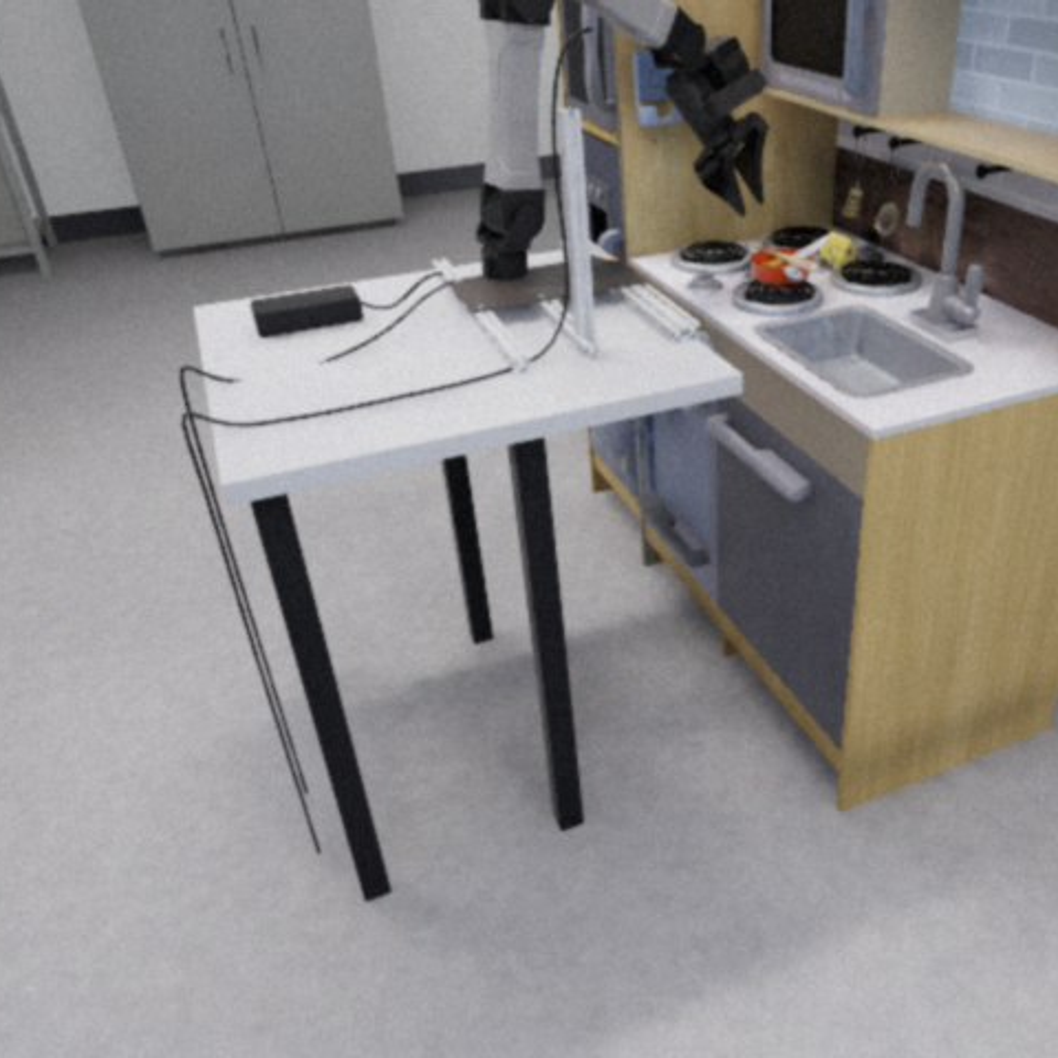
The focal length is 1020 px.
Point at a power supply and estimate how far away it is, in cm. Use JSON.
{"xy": [265, 309], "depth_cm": 125.9}
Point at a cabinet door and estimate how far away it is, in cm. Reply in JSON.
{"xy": [792, 618], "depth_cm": 142.3}
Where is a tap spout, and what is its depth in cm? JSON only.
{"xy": [922, 177], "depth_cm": 130.8}
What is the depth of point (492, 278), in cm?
136.9
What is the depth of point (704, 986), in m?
1.216
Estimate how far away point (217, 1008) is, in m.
1.206
